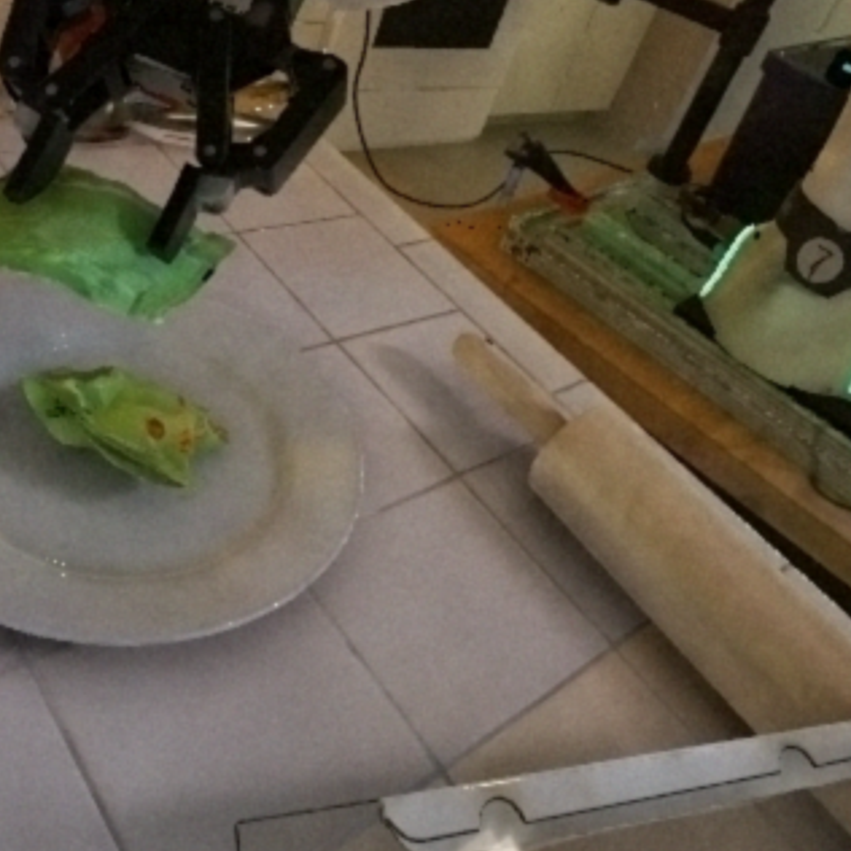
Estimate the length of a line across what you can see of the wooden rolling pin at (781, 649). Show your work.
Real span: about 5.7 cm
Edges: (729, 704), (821, 608)
Span in the image = sqrt((821 - 729)^2 + (704 - 608)^2) = 133 px
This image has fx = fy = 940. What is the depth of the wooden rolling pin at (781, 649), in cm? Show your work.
Depth = focal length * real span / span in the image = 940 * 5.7 / 133 = 40.3 cm
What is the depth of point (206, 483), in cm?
41.6
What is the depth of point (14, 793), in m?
0.301
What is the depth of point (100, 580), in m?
0.353
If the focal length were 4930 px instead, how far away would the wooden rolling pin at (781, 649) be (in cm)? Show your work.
Depth = focal length * real span / span in the image = 4930 * 5.7 / 133 = 211.3 cm
